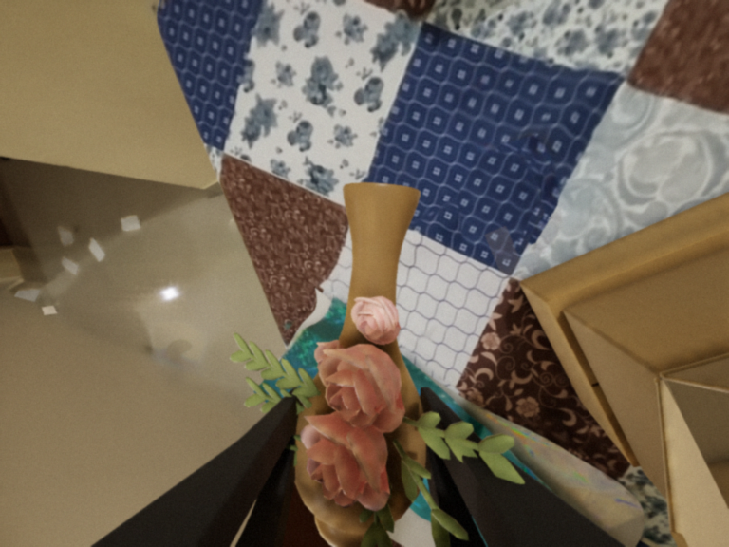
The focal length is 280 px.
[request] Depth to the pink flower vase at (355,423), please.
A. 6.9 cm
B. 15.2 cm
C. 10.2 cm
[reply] A
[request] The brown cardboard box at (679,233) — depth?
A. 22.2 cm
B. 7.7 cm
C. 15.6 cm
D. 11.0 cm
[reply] A
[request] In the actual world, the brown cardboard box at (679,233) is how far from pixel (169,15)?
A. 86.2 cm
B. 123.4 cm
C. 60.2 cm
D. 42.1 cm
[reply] C
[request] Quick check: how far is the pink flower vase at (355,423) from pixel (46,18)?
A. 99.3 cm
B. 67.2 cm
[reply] B
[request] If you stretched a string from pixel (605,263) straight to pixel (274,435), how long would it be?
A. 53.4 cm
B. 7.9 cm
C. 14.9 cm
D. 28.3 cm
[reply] D
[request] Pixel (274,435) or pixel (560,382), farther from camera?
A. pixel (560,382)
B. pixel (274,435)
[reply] A
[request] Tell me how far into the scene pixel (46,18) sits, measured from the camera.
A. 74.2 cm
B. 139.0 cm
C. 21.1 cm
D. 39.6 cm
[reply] D
